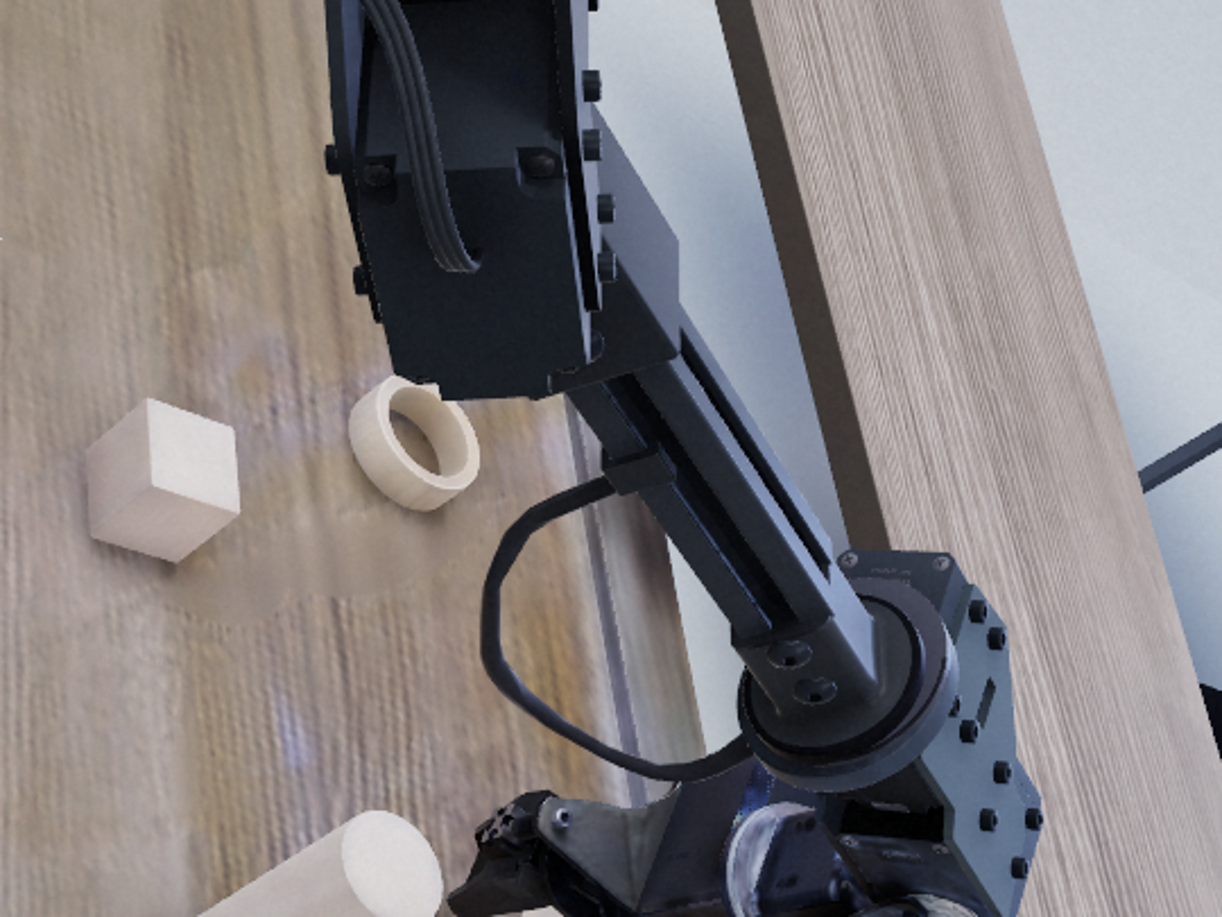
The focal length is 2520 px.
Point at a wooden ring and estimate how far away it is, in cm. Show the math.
Location: (453, 451)
Opposite edges: (373, 388), (454, 495)
Size in pixels = √((454 − 373)² + (495 − 388)²) = 134 px
Actual size ≈ 4.1 cm
Distance = focal length × actual size ÷ size in pixels = 2520 × 4.1 ÷ 134 = 77.1 cm
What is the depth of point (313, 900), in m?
0.581
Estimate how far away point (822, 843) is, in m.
0.614
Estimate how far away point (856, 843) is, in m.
0.562
